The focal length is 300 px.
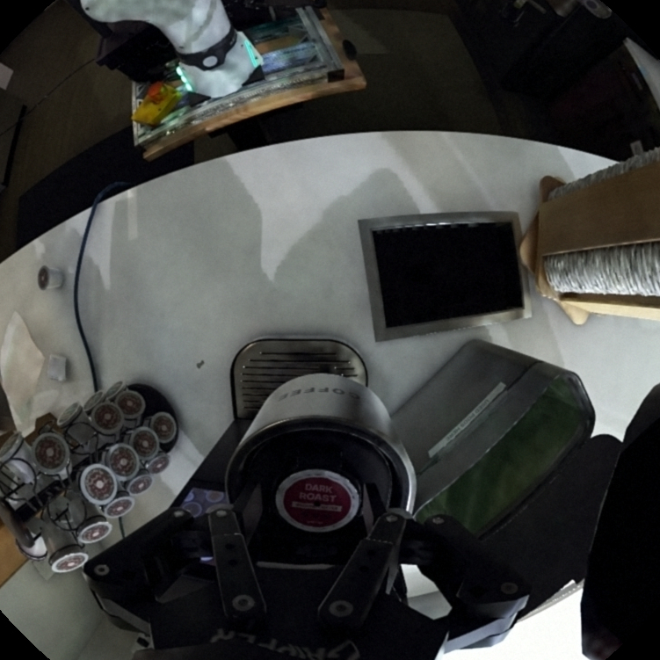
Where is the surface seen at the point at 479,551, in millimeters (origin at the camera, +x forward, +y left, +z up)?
(73, -52, -76)

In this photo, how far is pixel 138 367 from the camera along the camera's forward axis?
0.454m

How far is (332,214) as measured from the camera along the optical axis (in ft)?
1.393

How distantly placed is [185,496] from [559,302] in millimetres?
631

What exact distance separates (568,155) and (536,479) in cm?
61.6

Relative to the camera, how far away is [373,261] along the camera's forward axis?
431 mm

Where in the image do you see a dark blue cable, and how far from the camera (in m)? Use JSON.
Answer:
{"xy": [76, 296], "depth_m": 0.406}

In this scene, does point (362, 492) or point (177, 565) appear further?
point (362, 492)

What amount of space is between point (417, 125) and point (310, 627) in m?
1.653

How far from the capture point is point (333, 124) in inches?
47.23

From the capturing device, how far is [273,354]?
1.343ft

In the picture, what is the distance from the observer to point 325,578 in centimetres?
7.1

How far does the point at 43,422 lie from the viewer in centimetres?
43.0

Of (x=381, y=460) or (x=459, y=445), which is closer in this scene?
(x=381, y=460)

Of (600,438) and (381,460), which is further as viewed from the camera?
(600,438)

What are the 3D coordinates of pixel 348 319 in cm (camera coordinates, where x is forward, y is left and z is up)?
(44.3, -2.8, 1.6)

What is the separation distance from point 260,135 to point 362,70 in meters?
1.018

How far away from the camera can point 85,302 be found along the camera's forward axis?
17.34 inches

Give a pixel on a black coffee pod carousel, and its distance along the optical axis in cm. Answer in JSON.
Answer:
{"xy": [43, 498], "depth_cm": 18.7}
